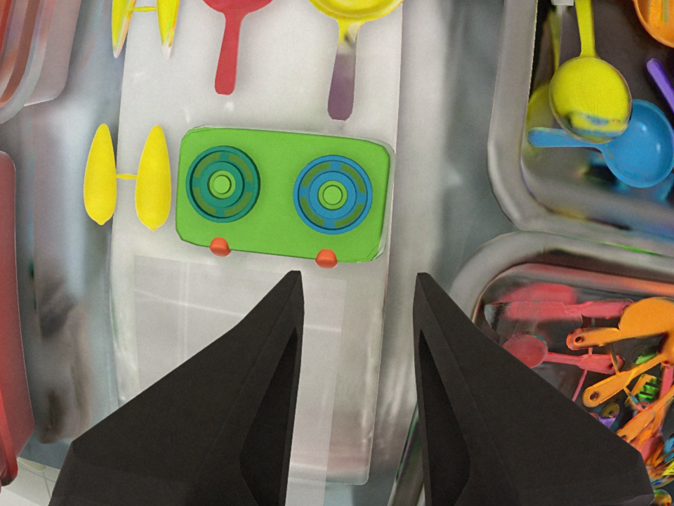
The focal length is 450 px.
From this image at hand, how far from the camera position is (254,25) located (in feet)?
0.566

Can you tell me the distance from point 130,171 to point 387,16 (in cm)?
13.3

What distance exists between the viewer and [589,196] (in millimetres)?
170

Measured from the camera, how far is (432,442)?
0.093 metres

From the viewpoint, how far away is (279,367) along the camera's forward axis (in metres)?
0.104

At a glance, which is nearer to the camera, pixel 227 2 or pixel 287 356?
pixel 287 356

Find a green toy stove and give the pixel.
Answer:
(349,209)

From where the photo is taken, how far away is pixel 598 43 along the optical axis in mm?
172

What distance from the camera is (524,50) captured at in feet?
0.441

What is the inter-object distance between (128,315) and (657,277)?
239mm

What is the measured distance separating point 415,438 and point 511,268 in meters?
0.076

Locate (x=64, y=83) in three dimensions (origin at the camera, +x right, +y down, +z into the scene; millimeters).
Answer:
(-138, -84, 185)

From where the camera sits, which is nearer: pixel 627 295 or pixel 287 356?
pixel 287 356

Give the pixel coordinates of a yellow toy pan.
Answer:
(574, 95)

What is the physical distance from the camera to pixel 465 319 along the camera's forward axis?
0.276 ft

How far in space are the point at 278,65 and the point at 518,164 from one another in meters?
0.106

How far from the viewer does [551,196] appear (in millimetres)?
160

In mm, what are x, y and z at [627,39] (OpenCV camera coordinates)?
(144, -106, 171)

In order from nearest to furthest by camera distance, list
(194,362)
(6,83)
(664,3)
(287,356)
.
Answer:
(194,362)
(287,356)
(6,83)
(664,3)
